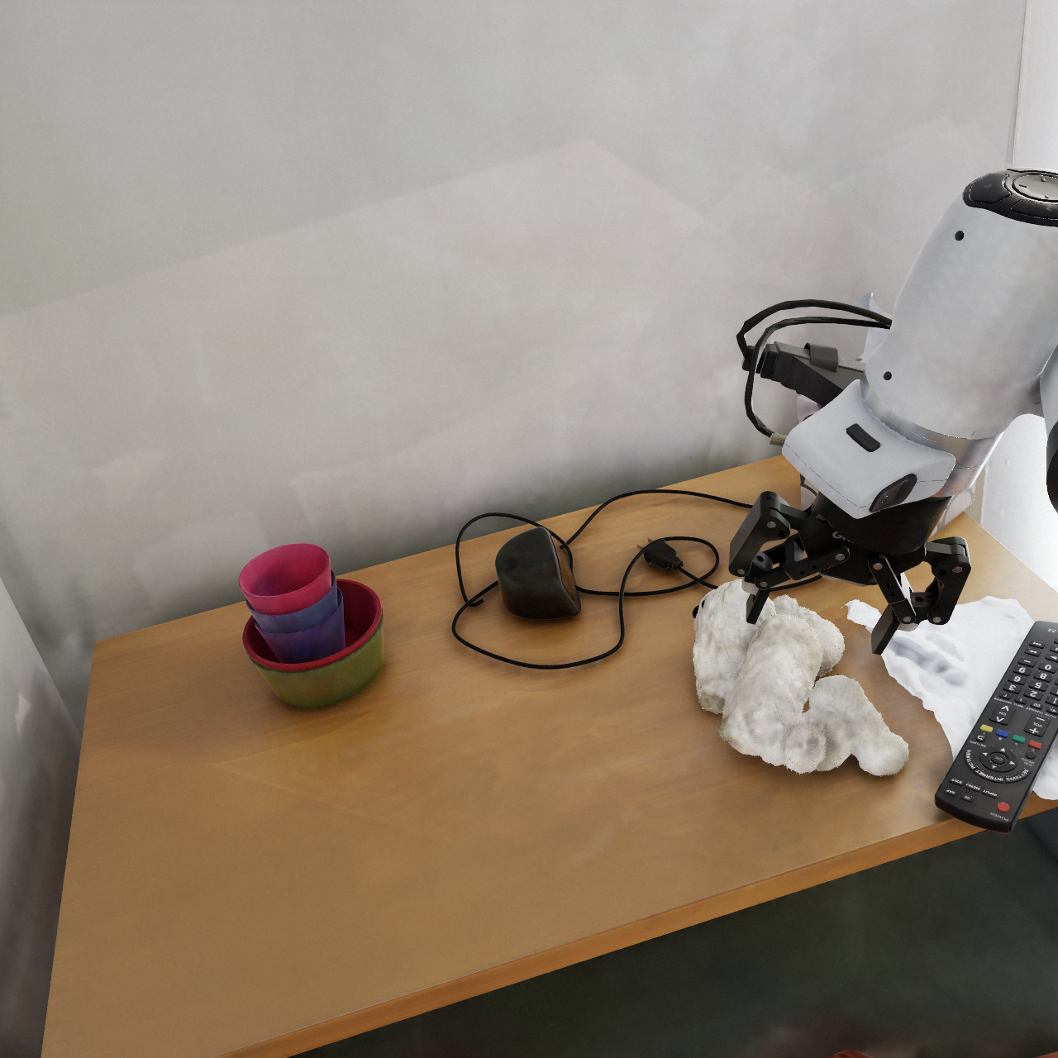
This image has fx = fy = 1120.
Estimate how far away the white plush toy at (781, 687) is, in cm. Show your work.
Actual size ≈ 15.9 cm
Edges: (721, 585), (830, 769)
Size in the image = √((830 − 721)² + (769 − 585)²) = 214 px
Distance from the camera = focal length × actual size ÷ size in the image = 1120 × 15.9 ÷ 214 = 83.2 cm
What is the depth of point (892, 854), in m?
0.745
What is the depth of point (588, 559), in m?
1.052
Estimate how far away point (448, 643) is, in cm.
97.9
